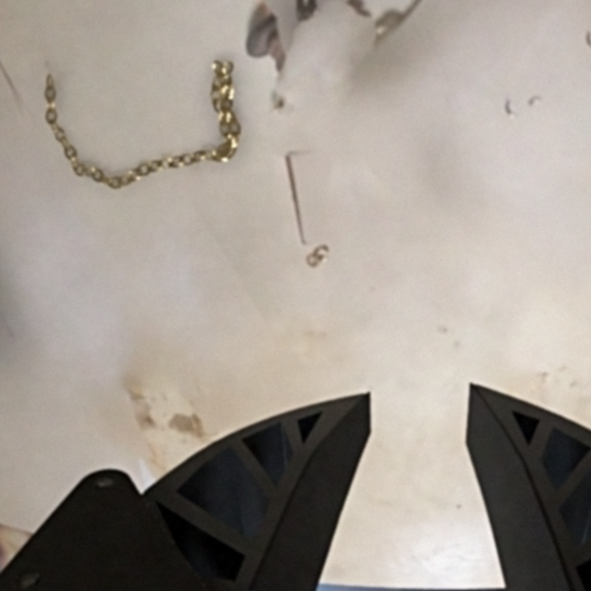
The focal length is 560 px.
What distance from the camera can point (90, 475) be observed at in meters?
0.07

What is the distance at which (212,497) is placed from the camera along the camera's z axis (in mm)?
86

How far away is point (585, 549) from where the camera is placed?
0.06m

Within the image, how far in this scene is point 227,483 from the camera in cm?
8.9

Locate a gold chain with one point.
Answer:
[218,75]

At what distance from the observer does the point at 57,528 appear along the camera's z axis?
5.7cm
